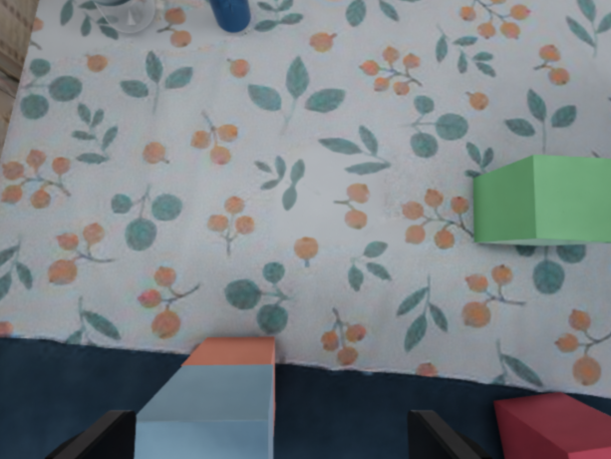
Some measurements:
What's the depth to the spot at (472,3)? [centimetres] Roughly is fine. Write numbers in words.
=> thirty-three centimetres
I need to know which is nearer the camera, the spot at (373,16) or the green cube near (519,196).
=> the green cube near (519,196)
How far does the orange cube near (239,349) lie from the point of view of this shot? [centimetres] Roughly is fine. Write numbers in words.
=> twenty-three centimetres
